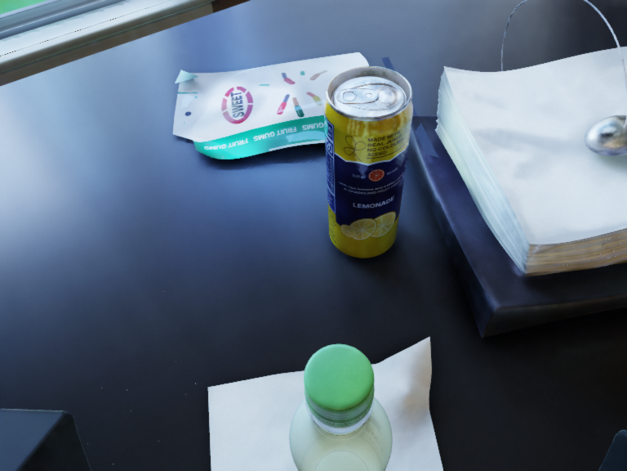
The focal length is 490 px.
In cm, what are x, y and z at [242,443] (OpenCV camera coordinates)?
(-4.6, 13.4, 31.6)

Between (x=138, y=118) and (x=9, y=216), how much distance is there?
16.2cm

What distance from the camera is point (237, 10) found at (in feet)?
2.19

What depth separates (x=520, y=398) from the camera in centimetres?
32.7

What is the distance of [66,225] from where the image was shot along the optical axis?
44.3 centimetres

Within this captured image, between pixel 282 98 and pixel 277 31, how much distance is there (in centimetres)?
16.0

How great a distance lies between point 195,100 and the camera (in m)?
0.54

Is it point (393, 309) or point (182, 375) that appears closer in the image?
point (182, 375)

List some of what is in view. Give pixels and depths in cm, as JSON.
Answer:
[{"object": "black napkin holder", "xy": [474, 251], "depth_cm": 36.2}]

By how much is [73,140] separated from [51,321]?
0.22 metres

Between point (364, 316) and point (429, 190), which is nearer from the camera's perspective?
point (364, 316)

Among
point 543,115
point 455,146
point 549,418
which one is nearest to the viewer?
point 549,418

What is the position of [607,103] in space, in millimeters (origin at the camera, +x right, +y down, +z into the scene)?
(227, -102, 379)

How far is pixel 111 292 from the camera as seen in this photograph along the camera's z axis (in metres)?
0.40

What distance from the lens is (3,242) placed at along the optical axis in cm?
43.4

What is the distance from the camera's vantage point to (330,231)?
40.4 cm

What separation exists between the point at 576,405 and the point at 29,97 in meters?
0.62

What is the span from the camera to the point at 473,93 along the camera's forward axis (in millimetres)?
398
